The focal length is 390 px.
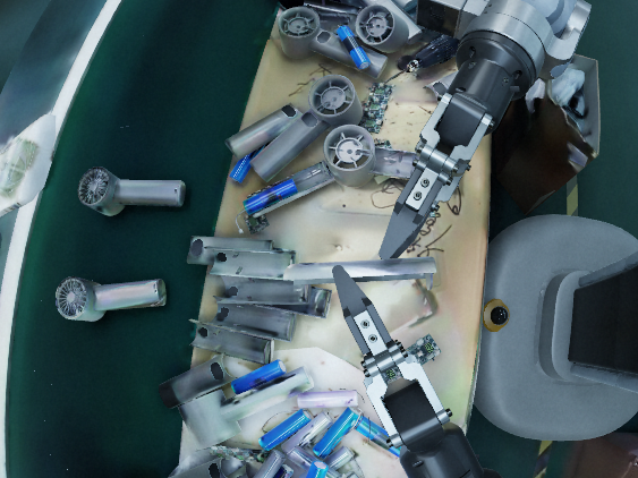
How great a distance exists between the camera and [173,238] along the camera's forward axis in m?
0.484

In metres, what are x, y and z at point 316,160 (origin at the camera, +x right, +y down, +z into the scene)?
(-0.003, -0.096, 0.469)

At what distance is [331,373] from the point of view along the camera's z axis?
411 millimetres

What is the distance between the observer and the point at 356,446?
38.8 cm

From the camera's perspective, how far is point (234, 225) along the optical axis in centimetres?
46.7

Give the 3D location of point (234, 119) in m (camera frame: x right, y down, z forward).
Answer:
(-0.116, -0.163, 0.509)

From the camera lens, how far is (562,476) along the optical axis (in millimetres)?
881

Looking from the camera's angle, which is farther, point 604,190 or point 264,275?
point 604,190

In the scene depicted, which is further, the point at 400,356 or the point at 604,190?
the point at 604,190

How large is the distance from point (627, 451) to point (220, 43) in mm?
1262

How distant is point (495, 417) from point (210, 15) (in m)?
0.990

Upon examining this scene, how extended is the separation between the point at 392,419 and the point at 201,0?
691 millimetres

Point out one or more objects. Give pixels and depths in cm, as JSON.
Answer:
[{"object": "grey housing", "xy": [255, 257], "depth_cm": 41.9}]

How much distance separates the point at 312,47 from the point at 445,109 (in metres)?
0.300

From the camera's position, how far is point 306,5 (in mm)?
527

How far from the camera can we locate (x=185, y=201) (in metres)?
0.493

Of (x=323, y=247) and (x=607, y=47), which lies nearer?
(x=323, y=247)

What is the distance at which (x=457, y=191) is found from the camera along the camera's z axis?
0.434 metres
